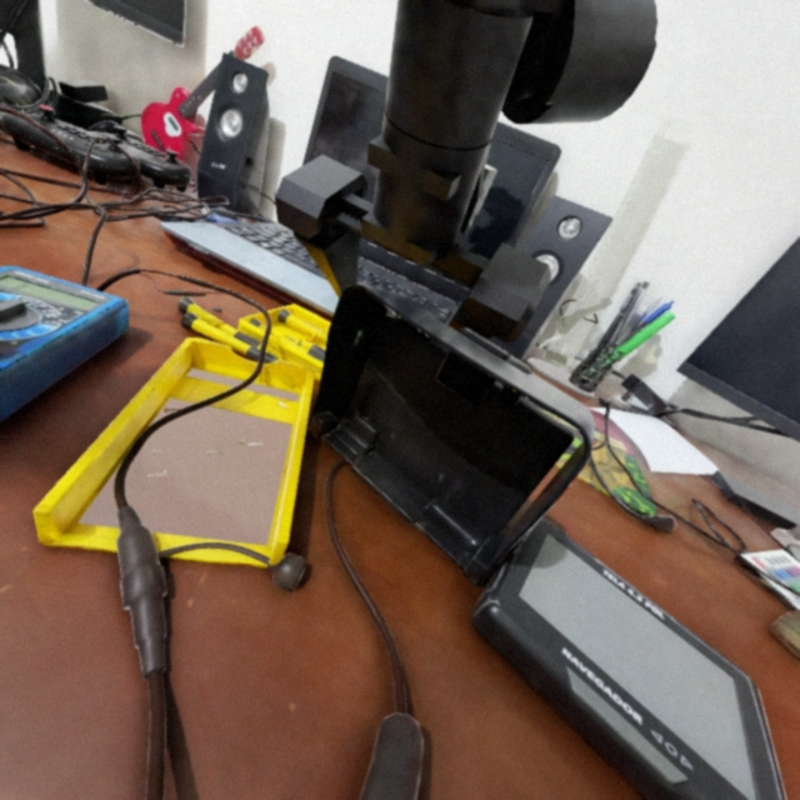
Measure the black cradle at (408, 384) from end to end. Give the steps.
Actual size ≈ 13.8 cm
Edge pixels: (333, 314), (547, 512)
Apparent size = √((547 - 333)² + (512 - 314)²) = 292 px
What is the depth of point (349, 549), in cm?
17.2
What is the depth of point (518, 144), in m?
0.460
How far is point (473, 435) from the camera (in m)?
0.190
